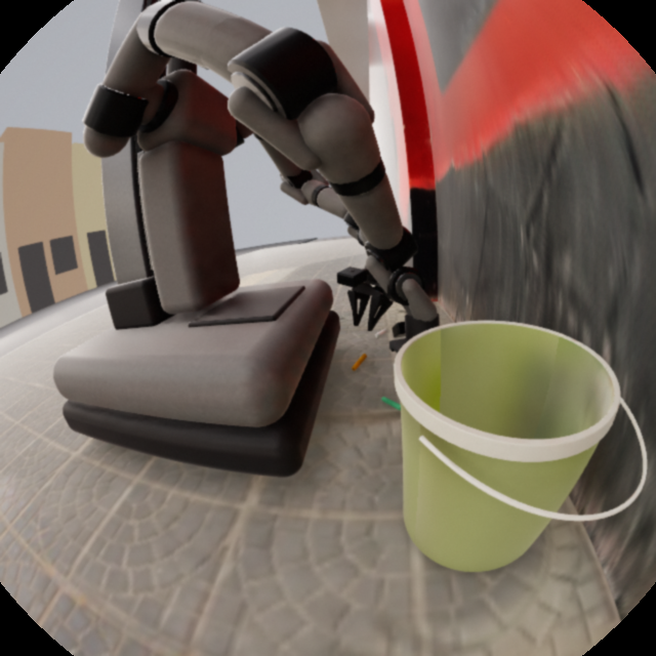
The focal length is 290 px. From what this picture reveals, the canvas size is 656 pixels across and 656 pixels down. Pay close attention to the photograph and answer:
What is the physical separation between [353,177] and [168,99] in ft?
1.028

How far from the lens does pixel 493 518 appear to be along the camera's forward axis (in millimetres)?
147

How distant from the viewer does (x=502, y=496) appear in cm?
11.4

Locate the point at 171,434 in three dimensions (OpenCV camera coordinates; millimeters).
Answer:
(-197, 134, 307)

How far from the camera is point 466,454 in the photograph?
0.476 feet

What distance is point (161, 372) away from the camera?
289mm

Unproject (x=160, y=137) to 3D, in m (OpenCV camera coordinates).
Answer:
(-0.254, -0.288, 0.313)

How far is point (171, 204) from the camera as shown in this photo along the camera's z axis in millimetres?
357

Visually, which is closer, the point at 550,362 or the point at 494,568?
the point at 494,568

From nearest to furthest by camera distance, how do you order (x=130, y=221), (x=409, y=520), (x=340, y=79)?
(x=340, y=79) → (x=409, y=520) → (x=130, y=221)

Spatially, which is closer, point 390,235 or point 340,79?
point 340,79

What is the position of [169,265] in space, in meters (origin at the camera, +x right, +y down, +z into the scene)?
(-0.247, -0.097, 0.392)

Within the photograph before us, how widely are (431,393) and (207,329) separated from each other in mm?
307

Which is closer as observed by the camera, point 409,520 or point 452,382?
point 409,520

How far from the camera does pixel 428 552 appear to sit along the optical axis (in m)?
0.208

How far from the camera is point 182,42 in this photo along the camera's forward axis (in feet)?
0.514

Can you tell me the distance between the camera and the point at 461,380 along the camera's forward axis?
303mm

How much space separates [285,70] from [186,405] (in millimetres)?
336

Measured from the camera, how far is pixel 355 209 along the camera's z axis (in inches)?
11.81

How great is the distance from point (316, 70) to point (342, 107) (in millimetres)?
41

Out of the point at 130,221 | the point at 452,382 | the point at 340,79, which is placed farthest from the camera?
the point at 130,221

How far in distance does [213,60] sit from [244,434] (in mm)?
388

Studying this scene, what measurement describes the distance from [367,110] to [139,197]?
42.0 cm
